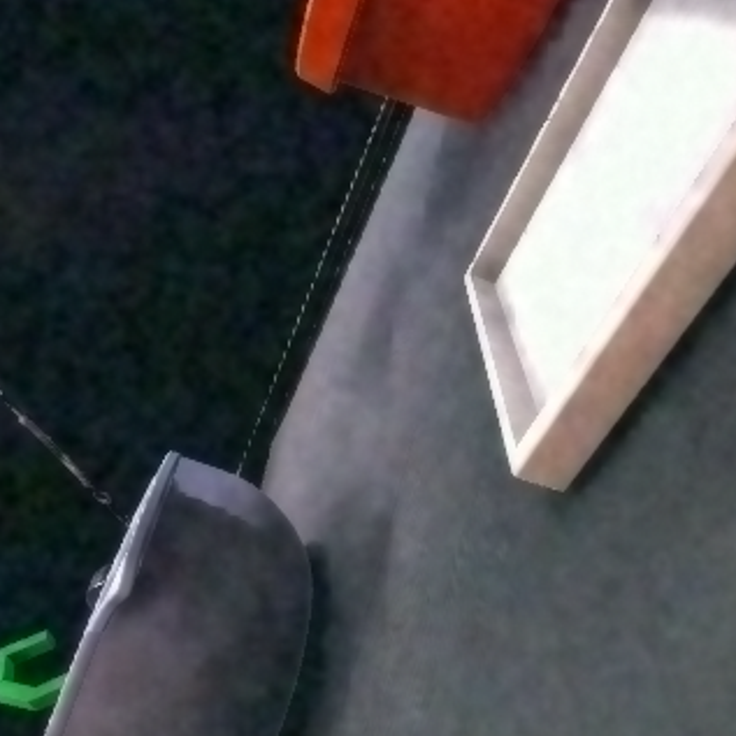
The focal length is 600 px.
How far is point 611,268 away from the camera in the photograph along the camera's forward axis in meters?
0.080

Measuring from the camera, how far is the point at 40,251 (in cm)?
53.6

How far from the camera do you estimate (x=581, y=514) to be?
0.071 meters

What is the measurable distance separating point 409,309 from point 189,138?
317 millimetres

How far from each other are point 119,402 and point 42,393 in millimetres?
57

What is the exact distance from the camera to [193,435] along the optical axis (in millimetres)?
625

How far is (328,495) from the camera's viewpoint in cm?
24.4

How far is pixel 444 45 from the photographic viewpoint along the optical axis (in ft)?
0.588

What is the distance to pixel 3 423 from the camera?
0.630 metres

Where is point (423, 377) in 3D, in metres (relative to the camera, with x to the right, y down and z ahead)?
(0.020, 0.005, 0.169)

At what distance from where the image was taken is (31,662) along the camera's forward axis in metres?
0.592

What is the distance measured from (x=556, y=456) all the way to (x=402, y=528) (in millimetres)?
75

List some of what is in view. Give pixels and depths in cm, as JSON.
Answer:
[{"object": "dish", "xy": [734, 29], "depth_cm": 7.0}, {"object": "tree", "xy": [412, 12], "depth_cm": 17.3}]

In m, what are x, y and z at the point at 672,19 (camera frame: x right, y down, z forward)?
(0.048, -0.053, 0.089)
